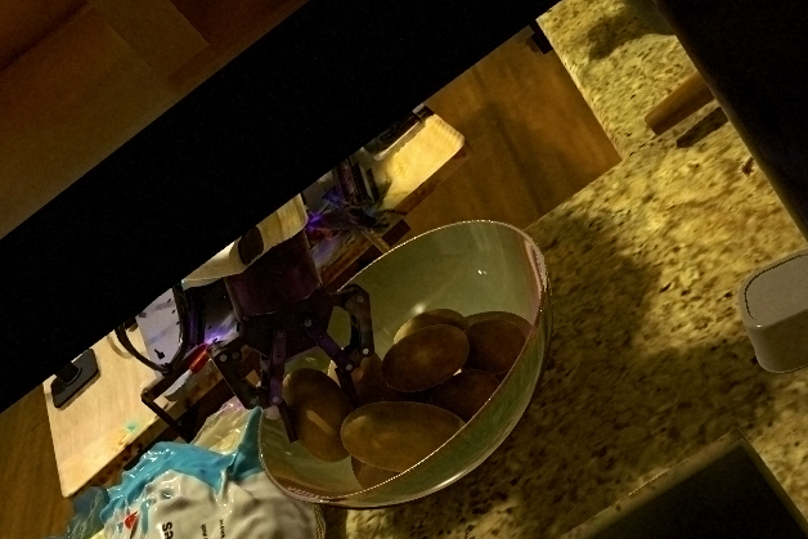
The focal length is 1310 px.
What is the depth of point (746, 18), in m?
0.669
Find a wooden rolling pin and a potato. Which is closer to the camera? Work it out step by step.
Wooden rolling pin: pixel (686, 104), depth: about 120.9 cm
Potato: pixel (448, 351), depth: about 109.0 cm
Depths: 109.0 < 120.9
Closer to the camera: potato
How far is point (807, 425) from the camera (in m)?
0.909
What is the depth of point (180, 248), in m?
0.517
